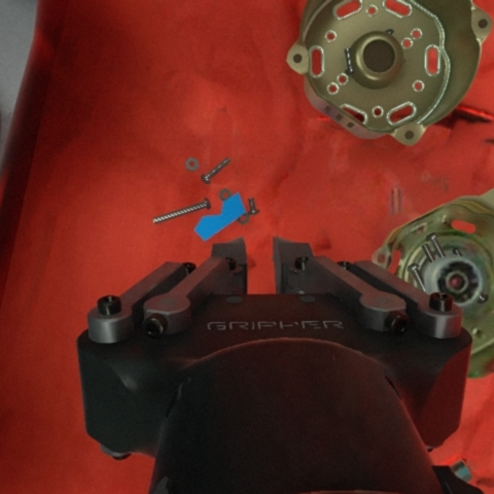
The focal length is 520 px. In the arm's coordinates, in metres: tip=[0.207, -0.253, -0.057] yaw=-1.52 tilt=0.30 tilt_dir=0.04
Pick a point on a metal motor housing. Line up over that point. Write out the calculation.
Metal motor housing: pixel (452, 34)
Going straight down, the gripper lands at: (255, 239)
Gap right in the image ≈ 0.096 m
Gap up in the image ≈ 0.098 m
Image right, in the arm's axes = (cos(yaw), sin(yaw)) = (cos(-1.52), sin(-1.52)) = (0.051, -0.999)
Image up, in the arm's axes = (-sin(yaw), cos(yaw)) = (0.999, 0.051)
Move = gap right × image right + gap up × image up = 0.096 × (0.051, -0.999) + 0.098 × (0.999, 0.051) = (0.103, -0.091) m
Target = tip + move = (0.207, -0.253) + (0.103, -0.091) = (0.310, -0.344) m
Length of the move = √(0.103² + (-0.091)²) = 0.137 m
Lined up already (within 0.02 m)? 0.137 ≥ 0.02, so no
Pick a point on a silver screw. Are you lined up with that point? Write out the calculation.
Silver screw: pixel (189, 208)
Going straight down, the gripper lands at: (255, 239)
Gap right in the image ≈ -0.031 m
Gap up in the image ≈ 0.016 m
Image right, in the arm's axes = (cos(yaw), sin(yaw)) = (cos(-1.52), sin(-1.52)) = (0.051, -0.999)
Image up, in the arm's axes = (-sin(yaw), cos(yaw)) = (0.999, 0.051)
Move = gap right × image right + gap up × image up = -0.031 × (0.051, -0.999) + 0.016 × (0.999, 0.051) = (0.014, 0.032) m
Target = tip + move = (0.207, -0.253) + (0.014, 0.032) = (0.221, -0.221) m
Length of the move = √(0.014² + 0.032²) = 0.035 m
Lined up (within 0.02 m)? 0.035 ≥ 0.02, so no
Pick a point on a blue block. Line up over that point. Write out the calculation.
Blue block: pixel (203, 230)
Going straight down, the gripper lands at: (255, 239)
Gap right in the image ≈ -0.025 m
Gap up in the image ≈ 0.004 m
Image right, in the arm's axes = (cos(yaw), sin(yaw)) = (cos(-1.52), sin(-1.52)) = (0.051, -0.999)
Image up, in the arm's axes = (-sin(yaw), cos(yaw)) = (0.999, 0.051)
Move = gap right × image right + gap up × image up = -0.025 × (0.051, -0.999) + 0.004 × (0.999, 0.051) = (0.003, 0.025) m
Target = tip + move = (0.207, -0.253) + (0.003, 0.025) = (0.210, -0.228) m
Length of the move = √(0.003² + 0.025²) = 0.025 m
Lined up already (within 0.02 m)? 0.025 ≥ 0.02, so no
